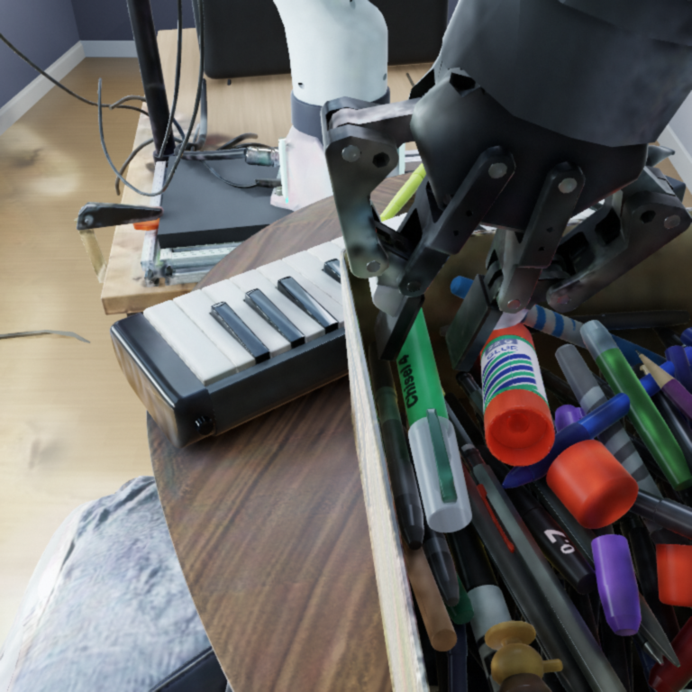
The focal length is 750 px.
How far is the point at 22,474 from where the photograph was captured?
5.523 feet

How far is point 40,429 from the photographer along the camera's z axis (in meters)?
1.796

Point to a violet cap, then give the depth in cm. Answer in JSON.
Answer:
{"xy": [610, 580], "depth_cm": 25.4}

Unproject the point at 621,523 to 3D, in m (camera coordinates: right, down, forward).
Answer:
(0.124, 0.080, 0.341)

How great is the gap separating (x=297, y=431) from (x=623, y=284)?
189 mm

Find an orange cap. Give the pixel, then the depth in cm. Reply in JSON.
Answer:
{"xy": [583, 487], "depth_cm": 27.3}

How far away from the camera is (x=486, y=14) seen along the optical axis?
21.0 cm

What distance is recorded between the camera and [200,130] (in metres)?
1.237

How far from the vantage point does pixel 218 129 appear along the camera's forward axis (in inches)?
50.61

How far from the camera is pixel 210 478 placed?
388 millimetres

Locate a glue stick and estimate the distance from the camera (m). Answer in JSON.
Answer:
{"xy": [514, 423], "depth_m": 0.306}

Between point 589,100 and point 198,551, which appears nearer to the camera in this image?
point 589,100

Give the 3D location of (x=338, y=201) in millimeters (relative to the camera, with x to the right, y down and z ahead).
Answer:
(-3, -48, 251)

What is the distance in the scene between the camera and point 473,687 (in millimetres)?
282

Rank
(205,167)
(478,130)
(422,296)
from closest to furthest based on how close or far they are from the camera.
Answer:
(478,130)
(422,296)
(205,167)

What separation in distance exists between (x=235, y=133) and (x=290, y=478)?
0.992 meters

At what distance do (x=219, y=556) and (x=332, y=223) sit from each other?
1.057ft

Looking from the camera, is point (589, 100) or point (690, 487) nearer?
point (589, 100)

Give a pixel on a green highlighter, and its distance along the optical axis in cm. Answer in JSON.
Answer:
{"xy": [416, 382], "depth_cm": 30.8}

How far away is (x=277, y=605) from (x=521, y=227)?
18.9cm

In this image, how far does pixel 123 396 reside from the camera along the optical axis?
188.3 cm
